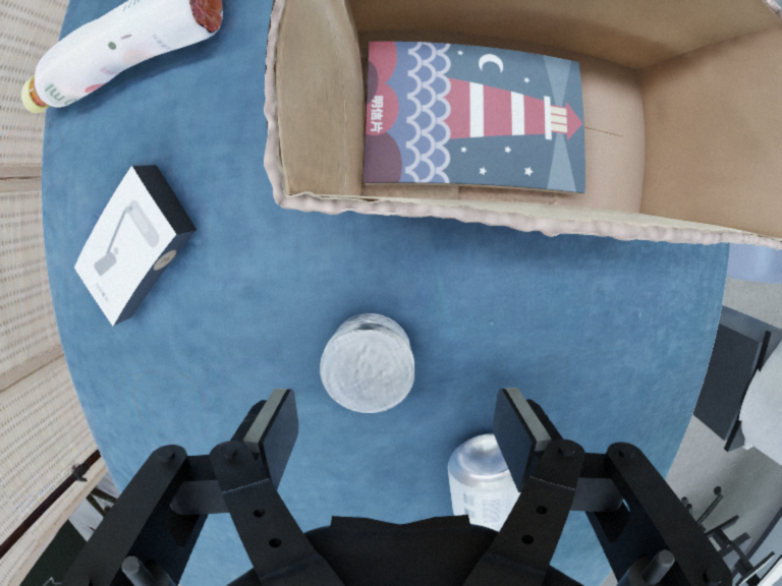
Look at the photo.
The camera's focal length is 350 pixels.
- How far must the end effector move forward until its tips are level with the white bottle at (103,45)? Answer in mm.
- roughly 68 millimetres
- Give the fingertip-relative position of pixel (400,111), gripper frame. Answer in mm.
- right by 4 millimetres; up by 137 millimetres; forward by 95 millimetres
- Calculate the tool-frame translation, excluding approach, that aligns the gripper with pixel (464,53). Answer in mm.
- right by 45 millimetres; up by 180 millimetres
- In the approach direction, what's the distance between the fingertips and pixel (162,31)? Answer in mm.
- roughly 73 millimetres
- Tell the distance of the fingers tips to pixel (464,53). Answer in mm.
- roughly 208 millimetres
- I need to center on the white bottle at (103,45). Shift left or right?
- left
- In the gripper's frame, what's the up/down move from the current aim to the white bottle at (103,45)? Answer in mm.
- up by 217 millimetres
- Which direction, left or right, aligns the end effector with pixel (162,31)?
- left
